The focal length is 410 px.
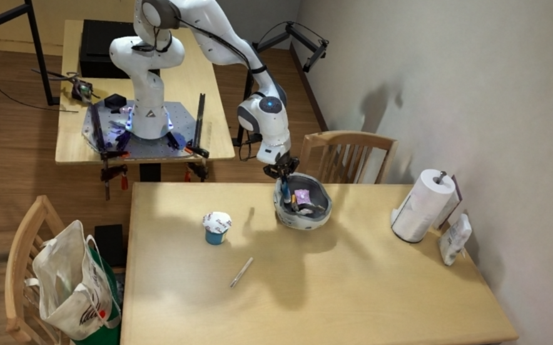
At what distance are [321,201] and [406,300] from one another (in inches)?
18.54

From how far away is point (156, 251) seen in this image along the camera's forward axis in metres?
1.373

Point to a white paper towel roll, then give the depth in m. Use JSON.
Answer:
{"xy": [426, 203], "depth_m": 1.488}

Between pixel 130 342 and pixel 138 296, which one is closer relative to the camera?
pixel 130 342

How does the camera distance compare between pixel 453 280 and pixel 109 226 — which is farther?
pixel 109 226

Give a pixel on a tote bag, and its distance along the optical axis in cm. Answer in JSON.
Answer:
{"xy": [93, 288], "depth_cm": 124.0}

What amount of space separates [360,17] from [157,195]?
1.998m

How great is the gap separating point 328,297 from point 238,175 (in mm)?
1621

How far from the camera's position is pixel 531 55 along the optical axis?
147.4 centimetres

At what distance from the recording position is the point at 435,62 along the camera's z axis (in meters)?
2.013

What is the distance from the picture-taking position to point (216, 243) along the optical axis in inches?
56.32

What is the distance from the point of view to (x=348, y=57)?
9.873ft

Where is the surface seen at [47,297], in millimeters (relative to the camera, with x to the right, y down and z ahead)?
(-689, 378, 1218)

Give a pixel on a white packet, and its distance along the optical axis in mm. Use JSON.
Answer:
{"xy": [459, 232], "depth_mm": 1504}

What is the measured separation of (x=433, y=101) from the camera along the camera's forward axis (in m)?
2.014

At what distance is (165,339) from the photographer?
3.804ft

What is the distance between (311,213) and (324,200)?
0.074 metres

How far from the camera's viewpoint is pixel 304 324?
4.185 feet

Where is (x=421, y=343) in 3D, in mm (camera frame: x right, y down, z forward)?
(471, 556, 1305)
